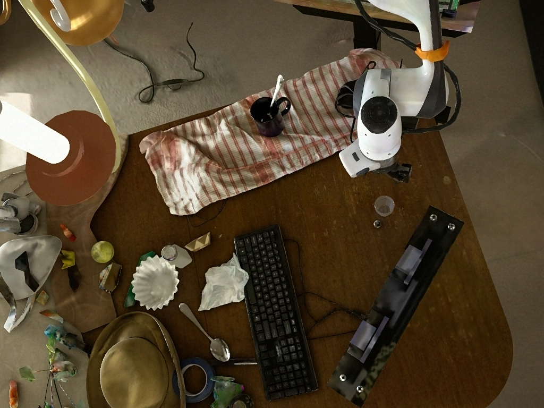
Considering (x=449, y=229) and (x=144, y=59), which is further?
(x=144, y=59)

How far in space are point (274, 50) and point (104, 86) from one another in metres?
0.937

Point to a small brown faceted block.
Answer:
[108,286]

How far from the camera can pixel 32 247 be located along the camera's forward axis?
1.396 m

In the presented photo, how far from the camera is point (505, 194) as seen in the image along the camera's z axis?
2.048 meters

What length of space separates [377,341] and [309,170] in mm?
569

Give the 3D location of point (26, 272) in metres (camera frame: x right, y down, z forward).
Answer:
(-0.699, 0.195, 1.386)

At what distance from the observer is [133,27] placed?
8.800ft

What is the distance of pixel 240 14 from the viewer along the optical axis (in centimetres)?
255.7

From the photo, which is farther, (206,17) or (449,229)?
(206,17)

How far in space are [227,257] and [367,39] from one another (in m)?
0.850

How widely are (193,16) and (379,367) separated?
221.0 cm

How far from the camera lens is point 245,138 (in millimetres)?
1450

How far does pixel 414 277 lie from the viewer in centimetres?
101.3

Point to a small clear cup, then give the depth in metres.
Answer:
(385,201), 1.308 metres

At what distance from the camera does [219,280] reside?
53.14 inches

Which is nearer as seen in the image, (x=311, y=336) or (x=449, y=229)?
(x=449, y=229)

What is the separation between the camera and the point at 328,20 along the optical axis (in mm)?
2439

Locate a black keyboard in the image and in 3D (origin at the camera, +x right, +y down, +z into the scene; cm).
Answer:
(261, 262), at (-2.9, 16.0, 133.9)

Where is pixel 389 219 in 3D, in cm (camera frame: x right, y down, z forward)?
(32.0, 4.3, 132.1)

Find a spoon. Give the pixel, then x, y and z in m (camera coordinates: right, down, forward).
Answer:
[220, 345], at (-0.141, 0.385, 1.321)
